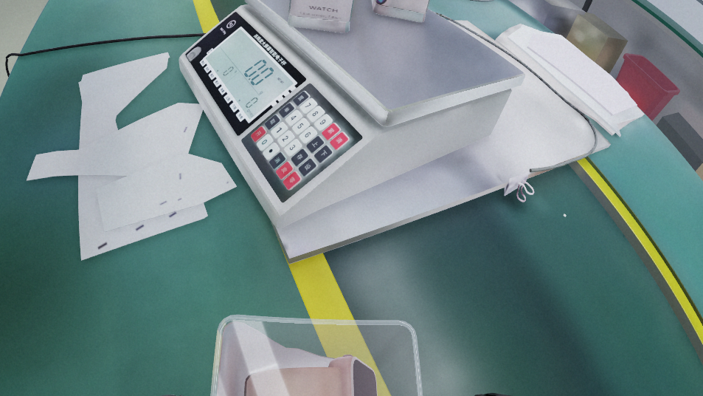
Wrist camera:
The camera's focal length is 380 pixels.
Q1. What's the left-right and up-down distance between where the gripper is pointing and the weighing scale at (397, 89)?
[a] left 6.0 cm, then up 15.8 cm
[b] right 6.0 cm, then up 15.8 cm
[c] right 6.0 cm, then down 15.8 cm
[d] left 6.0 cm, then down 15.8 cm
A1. [b] right 6.0 cm, then up 15.8 cm

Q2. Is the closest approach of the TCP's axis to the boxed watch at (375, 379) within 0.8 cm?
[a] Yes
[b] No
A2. [b] No

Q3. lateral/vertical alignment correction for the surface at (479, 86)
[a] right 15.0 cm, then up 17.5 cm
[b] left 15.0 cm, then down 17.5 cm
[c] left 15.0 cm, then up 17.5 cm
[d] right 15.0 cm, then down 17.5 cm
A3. [a] right 15.0 cm, then up 17.5 cm

